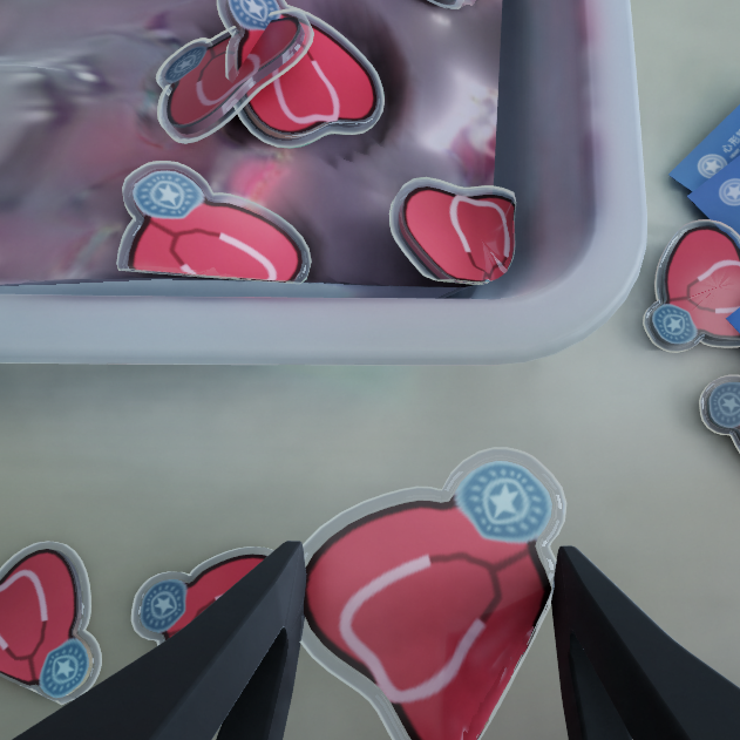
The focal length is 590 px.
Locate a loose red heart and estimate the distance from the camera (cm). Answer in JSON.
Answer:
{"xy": [439, 562], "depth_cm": 10.9}

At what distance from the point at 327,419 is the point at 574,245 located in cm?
11.7

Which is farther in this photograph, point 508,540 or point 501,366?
point 501,366

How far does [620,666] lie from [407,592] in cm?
4.6

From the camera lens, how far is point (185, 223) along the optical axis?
184mm

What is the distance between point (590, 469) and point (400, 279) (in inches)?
4.01

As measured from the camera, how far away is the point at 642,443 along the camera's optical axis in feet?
0.705

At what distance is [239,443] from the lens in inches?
9.28

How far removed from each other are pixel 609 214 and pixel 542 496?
88 mm

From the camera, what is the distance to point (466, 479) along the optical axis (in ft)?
0.372

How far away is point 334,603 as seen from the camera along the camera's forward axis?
0.108 meters

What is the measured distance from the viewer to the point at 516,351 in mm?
147

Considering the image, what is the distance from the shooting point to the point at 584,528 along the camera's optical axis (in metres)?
0.207

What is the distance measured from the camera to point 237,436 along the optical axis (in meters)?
0.237

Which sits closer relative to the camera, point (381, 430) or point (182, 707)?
point (182, 707)

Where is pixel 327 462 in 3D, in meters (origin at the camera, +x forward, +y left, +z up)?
(0.229, 0.015, -0.036)

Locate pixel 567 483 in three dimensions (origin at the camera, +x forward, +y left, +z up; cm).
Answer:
(21.4, -7.5, -4.4)

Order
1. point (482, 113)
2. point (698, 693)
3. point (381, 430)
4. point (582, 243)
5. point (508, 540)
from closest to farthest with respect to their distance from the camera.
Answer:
point (698, 693) → point (508, 540) → point (582, 243) → point (482, 113) → point (381, 430)
